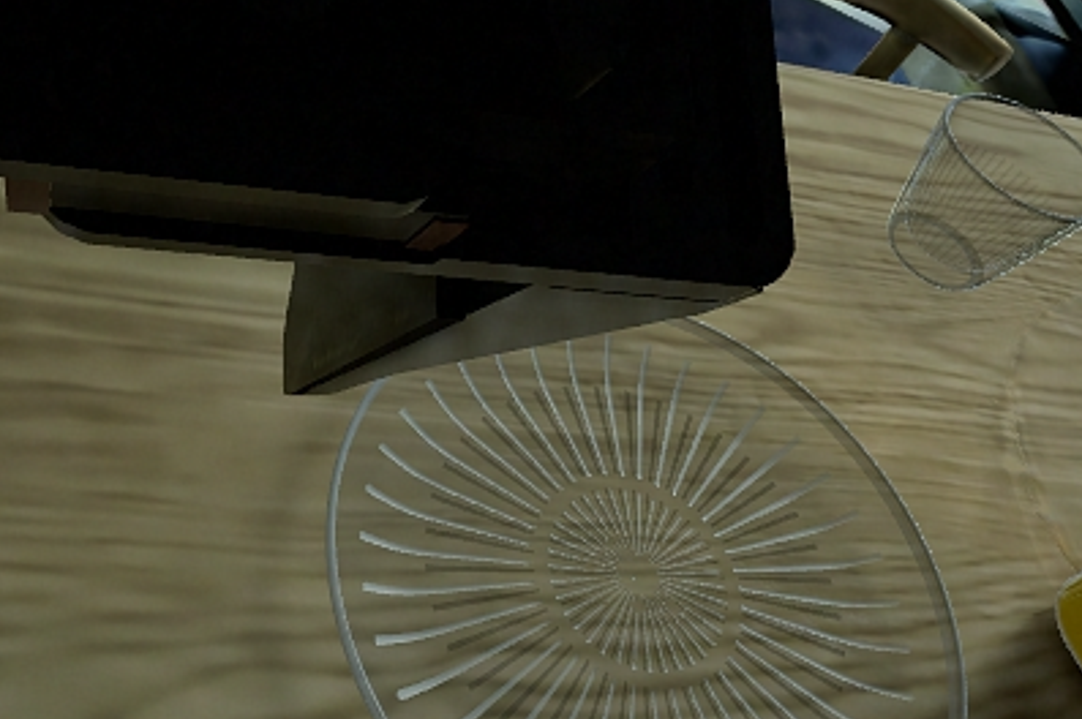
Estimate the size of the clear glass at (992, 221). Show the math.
True size ≈ 10.2 cm
Opposite edges: (958, 291), (1045, 117)
Size in the image = sqrt((1045 - 958)^2 + (291 - 117)^2) = 195 px
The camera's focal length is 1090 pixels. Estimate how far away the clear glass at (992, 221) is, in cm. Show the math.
Depth = focal length * true size / size in the image = 1090 * 10.2 / 195 = 57.0 cm
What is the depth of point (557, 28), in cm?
6.9
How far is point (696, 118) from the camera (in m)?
0.093
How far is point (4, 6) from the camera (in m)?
0.063
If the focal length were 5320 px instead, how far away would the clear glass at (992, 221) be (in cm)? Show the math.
Depth = focal length * true size / size in the image = 5320 * 10.2 / 195 = 278.3 cm
